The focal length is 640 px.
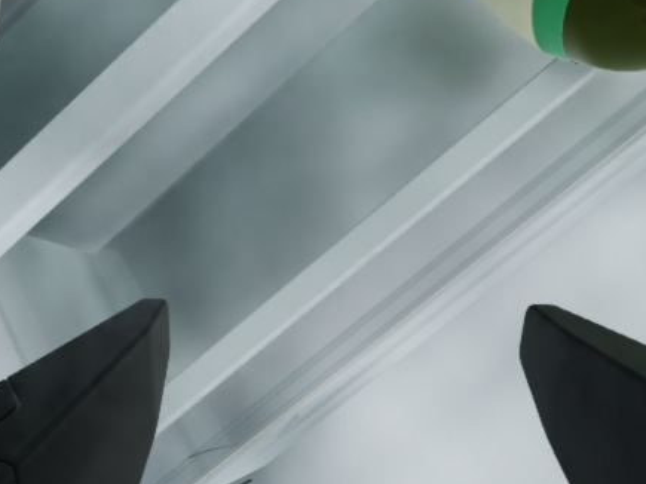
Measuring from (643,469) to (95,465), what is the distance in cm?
6.5

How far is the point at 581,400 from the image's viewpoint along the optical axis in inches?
3.63

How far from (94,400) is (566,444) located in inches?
2.61

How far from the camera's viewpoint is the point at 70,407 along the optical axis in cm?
6.6

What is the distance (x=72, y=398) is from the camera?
0.07 m

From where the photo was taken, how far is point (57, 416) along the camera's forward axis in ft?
0.21

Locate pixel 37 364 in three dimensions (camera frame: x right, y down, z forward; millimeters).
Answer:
(-34, 15, 76)

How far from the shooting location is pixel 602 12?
0.21 m

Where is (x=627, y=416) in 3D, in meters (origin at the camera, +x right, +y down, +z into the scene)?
(0.037, 0.021, 0.083)

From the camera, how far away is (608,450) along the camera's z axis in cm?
8.7

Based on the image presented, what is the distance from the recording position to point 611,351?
0.09 meters

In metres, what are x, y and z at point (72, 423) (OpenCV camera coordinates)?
(-0.026, 0.019, 0.067)

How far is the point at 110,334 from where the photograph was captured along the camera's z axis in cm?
8.7

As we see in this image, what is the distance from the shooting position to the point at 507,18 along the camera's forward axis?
25.4 centimetres
